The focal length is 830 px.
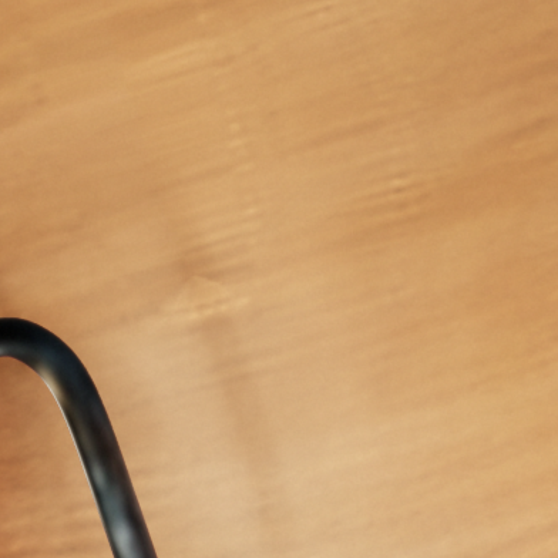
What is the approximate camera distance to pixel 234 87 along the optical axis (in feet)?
0.597

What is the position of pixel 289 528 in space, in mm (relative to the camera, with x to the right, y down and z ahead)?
(3, 57, 196)

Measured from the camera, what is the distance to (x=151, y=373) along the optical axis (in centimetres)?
19.6

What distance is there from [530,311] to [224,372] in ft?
0.229

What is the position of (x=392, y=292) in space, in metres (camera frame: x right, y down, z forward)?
(0.025, 0.003, 0.183)

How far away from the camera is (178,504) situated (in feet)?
0.655

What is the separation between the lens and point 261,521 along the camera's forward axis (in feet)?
0.645

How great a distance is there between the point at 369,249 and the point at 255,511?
0.218 feet

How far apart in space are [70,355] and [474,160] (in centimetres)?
9.1

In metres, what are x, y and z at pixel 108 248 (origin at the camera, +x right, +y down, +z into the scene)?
(-0.039, -0.007, 0.193)

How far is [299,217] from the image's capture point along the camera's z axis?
18.4 centimetres

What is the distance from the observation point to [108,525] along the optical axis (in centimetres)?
15.4

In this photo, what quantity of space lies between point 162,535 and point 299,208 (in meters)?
0.084

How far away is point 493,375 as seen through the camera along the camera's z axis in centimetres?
18.2

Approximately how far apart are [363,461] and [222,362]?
0.039 meters

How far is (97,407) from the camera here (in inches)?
6.04

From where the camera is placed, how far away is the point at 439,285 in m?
0.181
